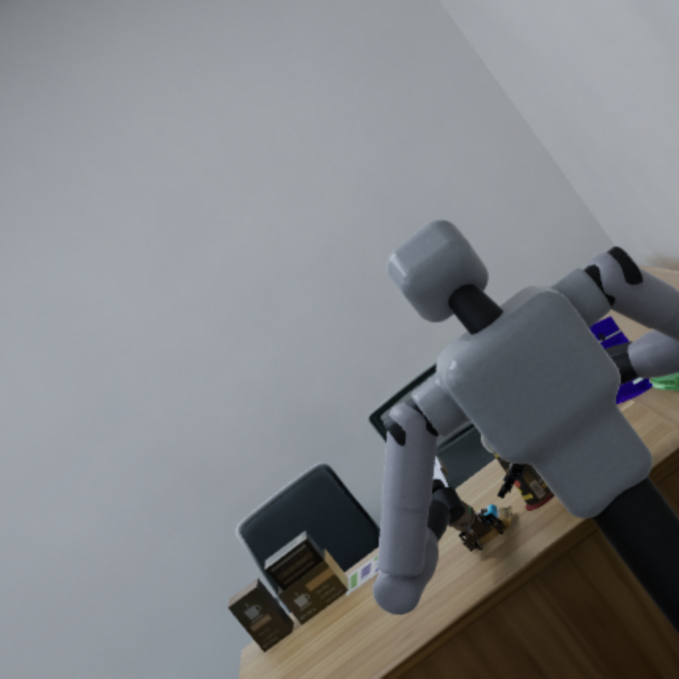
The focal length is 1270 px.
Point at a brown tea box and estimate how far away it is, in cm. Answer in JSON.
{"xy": [313, 585], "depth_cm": 318.5}
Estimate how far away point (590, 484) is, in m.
2.23
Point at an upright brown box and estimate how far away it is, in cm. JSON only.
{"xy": [260, 621], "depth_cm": 319.7}
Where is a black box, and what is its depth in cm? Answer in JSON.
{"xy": [300, 552], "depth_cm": 317.5}
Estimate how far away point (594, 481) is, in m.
2.23
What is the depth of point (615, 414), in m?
2.23
